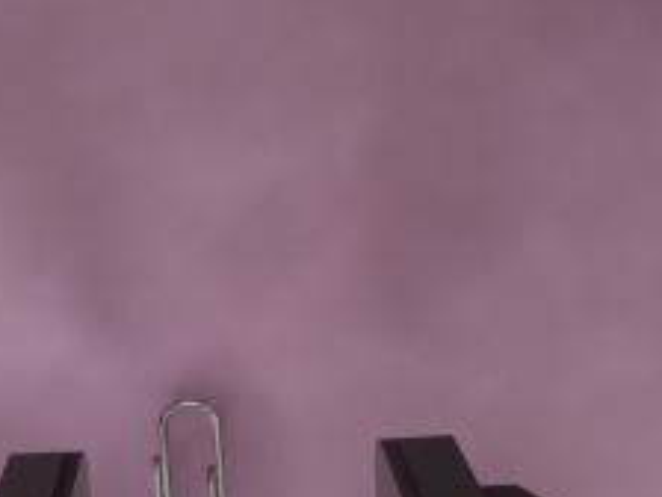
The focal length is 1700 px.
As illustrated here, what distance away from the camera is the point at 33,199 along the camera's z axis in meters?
0.181

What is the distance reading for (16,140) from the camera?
180 mm

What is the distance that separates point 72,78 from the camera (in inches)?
7.04

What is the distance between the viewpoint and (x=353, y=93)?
0.181 metres

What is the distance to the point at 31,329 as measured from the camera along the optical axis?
7.26 inches

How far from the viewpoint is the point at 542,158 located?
0.606 ft

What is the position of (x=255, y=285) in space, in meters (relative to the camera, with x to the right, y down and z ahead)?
(-0.008, 0.004, 0.185)

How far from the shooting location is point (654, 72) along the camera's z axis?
183 millimetres

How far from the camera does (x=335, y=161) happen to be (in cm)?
18.3

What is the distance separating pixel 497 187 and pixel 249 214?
2.7 centimetres

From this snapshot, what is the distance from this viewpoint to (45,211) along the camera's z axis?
0.596 ft

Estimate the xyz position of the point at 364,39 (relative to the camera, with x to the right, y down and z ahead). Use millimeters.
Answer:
(4, -22, 180)

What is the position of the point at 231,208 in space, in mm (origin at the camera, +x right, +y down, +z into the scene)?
(-11, -4, 183)
